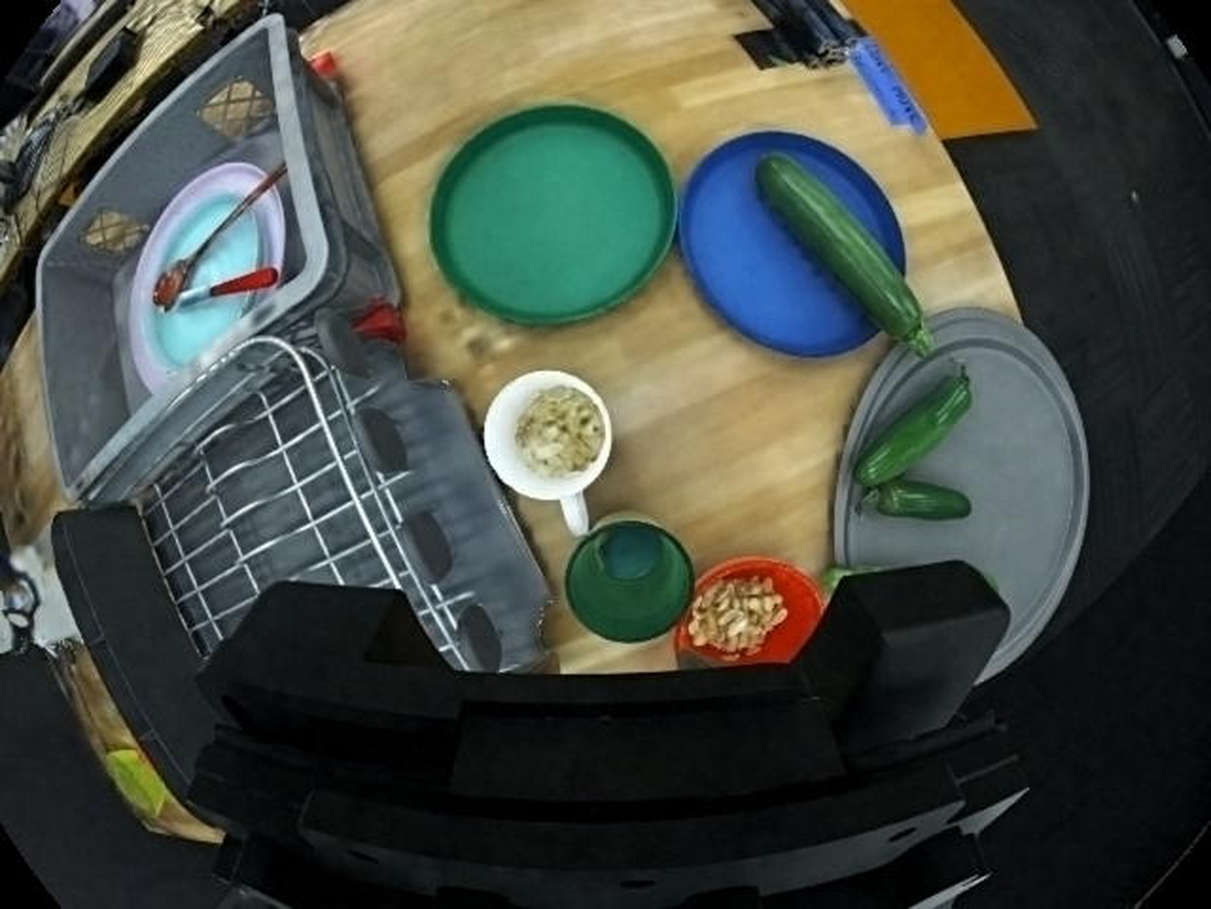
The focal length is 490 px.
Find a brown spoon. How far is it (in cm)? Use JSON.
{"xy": [175, 277], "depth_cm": 33.8}
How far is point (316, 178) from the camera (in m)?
0.25
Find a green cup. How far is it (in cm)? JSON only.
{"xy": [661, 591], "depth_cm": 31.9}
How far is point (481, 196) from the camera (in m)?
0.34
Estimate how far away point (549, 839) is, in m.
0.02
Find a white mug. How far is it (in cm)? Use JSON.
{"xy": [504, 421], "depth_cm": 30.3}
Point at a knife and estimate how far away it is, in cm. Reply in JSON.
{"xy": [258, 277], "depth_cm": 30.8}
